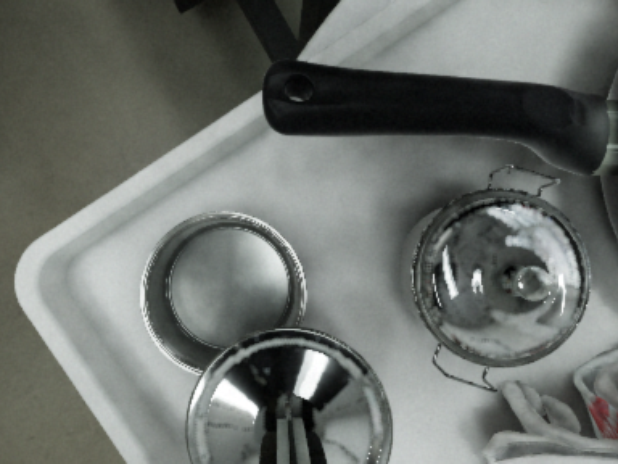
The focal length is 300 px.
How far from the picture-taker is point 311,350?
0.15m

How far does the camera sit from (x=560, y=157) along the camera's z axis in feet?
0.56

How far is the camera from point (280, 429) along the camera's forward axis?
5.14 inches

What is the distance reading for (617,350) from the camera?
0.23m

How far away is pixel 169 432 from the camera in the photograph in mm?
191

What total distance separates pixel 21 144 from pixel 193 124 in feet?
1.77

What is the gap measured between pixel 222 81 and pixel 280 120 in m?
0.94

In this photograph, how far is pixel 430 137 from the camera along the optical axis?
0.714 feet

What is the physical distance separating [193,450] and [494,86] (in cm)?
21.3

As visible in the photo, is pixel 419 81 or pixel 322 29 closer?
pixel 419 81

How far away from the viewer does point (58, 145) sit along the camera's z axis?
33.79 inches

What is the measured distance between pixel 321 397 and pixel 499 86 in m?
0.16

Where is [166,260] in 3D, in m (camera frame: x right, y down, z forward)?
(-0.093, 0.018, 0.186)

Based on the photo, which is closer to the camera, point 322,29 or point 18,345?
point 322,29

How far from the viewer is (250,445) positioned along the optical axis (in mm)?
142

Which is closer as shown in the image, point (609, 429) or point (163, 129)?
point (609, 429)

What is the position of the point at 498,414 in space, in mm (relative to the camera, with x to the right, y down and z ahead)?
(124, 123, 220)
